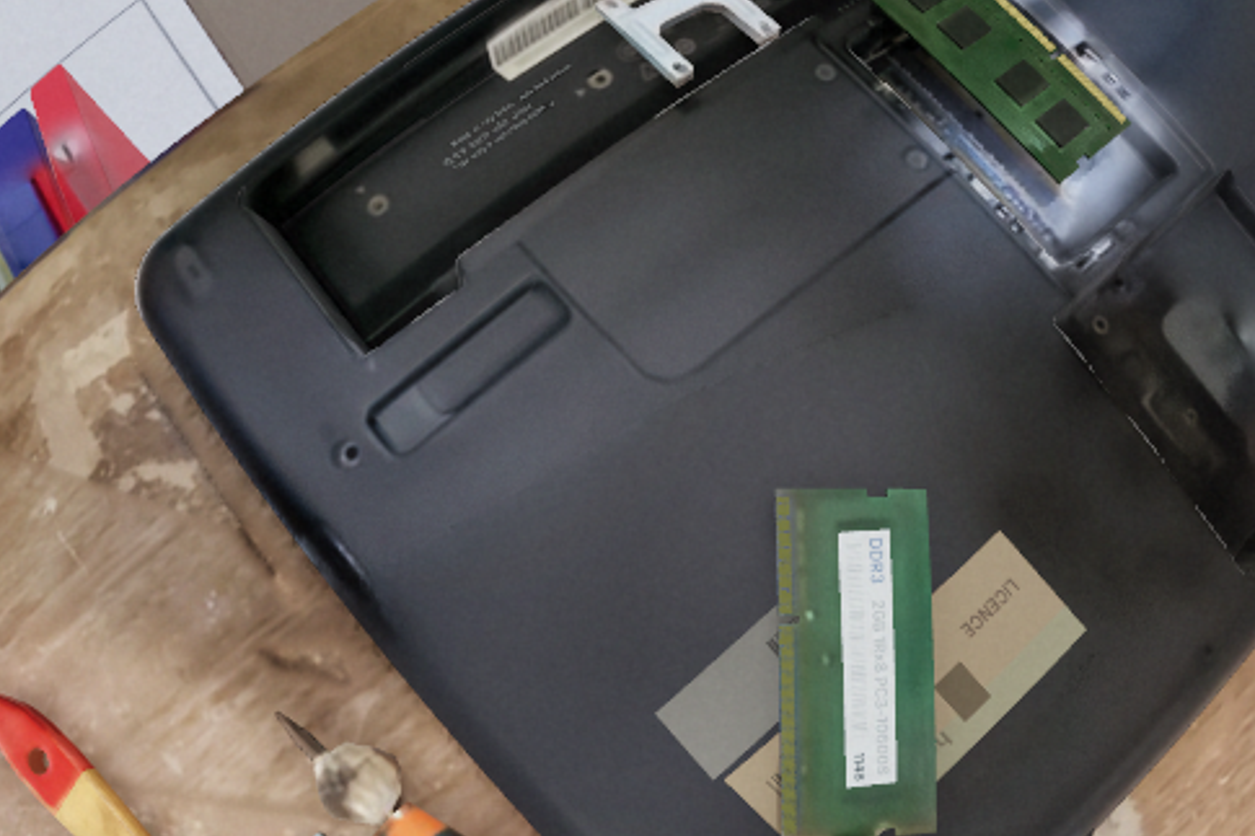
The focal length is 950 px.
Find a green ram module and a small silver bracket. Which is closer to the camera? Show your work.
Green ram module: pixel (844, 653), depth: about 17.7 cm
Small silver bracket: pixel (671, 9), depth: about 21.8 cm
Compare the depths: 17.7 < 21.8
Closer to the camera: green ram module
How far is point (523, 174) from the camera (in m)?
0.212
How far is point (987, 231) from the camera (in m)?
0.197
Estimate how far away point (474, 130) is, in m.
0.212
